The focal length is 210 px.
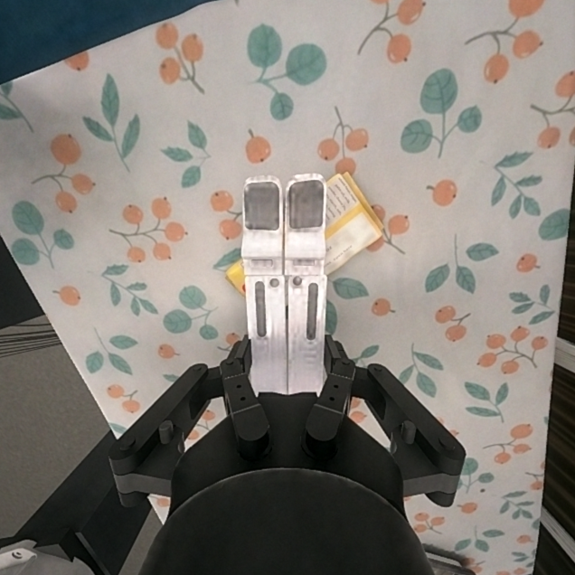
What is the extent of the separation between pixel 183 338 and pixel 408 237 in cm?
29.0

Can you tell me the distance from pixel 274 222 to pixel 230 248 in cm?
10.1

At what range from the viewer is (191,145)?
0.682ft

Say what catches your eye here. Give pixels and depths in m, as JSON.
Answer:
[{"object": "white folding laptop stand", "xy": [301, 316], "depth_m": 0.161}]

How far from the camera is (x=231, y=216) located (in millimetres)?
224

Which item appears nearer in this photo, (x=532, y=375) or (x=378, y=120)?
(x=378, y=120)

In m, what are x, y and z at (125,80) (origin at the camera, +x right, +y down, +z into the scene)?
(-0.150, -0.192, 0.195)

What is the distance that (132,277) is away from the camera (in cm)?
24.2

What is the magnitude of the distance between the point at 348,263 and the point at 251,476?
8.45 inches

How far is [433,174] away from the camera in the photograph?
21.3 centimetres

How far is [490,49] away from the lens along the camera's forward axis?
187mm

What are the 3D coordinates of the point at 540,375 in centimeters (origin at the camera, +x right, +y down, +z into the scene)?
(33.0, 11.6, 27.0)

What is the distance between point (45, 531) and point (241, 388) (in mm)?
614

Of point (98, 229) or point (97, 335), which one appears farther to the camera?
point (97, 335)

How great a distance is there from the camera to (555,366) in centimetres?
41.6

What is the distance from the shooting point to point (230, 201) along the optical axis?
0.723 ft

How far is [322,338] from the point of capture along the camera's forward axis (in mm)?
165

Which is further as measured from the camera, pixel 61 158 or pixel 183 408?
pixel 61 158
